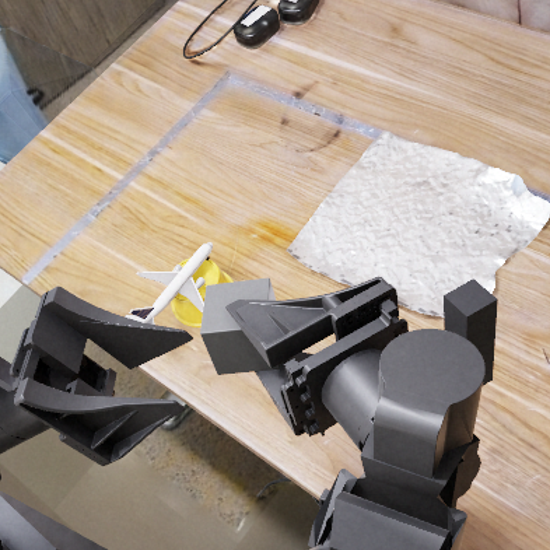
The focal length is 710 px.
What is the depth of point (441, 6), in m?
1.094
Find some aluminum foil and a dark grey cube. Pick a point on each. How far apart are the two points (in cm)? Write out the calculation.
Aluminum foil: pixel (475, 213), depth ≈ 90.0 cm
Dark grey cube: pixel (221, 346), depth ≈ 54.2 cm
Gap in the image plane ≈ 34.9 cm
Depth gap = 90.0 − 54.2 = 35.8 cm
Distance = √(gap in the image plane² + depth gap²) = √(34.9² + 35.8²) = 50.0 cm
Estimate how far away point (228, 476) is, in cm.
172.3
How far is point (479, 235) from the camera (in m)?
0.884
